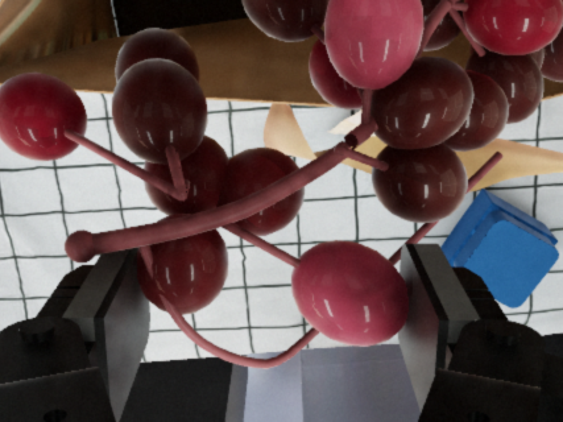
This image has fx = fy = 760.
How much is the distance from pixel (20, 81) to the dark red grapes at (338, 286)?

7.7 centimeters.

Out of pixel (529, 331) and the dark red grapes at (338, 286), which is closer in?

Pixel (529, 331).

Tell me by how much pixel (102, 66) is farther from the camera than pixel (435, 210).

19.3 centimeters.

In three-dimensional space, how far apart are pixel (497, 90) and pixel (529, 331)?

7.0 centimeters.

